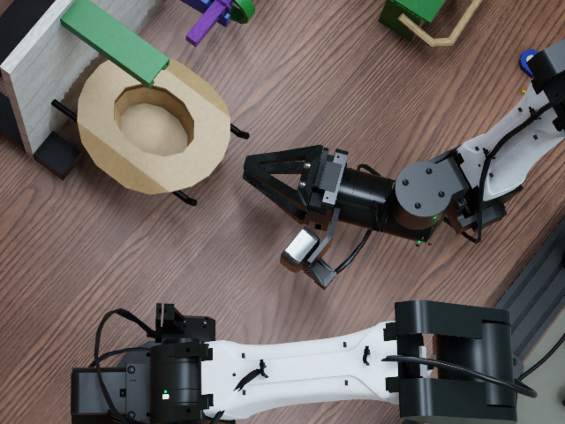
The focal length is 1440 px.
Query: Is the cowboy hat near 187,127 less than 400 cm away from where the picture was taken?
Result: Yes.
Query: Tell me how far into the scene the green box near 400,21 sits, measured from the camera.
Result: Roughly 163 cm.
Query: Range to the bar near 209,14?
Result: Roughly 154 cm.
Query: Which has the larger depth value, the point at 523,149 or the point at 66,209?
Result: The point at 66,209.
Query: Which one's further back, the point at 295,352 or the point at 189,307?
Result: The point at 189,307.
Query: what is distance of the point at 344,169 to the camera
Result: Roughly 149 cm.
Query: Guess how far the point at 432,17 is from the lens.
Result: Roughly 161 cm.
